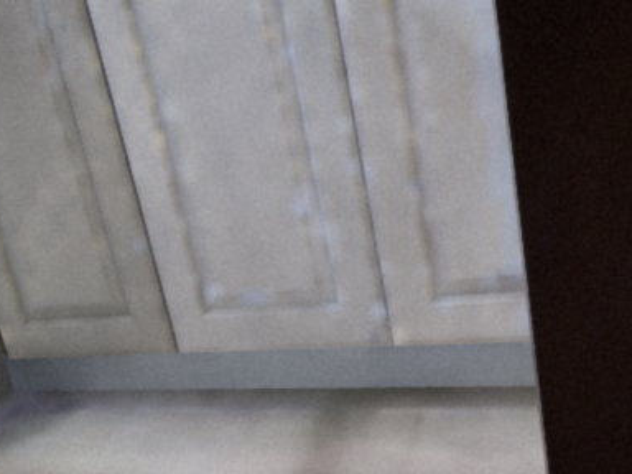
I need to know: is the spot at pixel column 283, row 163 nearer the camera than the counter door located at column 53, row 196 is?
yes
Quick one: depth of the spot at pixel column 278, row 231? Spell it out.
seventy-seven centimetres
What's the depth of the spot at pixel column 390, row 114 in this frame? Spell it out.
sixty-eight centimetres
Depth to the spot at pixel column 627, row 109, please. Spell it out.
thirty-three centimetres
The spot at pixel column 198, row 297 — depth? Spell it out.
eighty-four centimetres
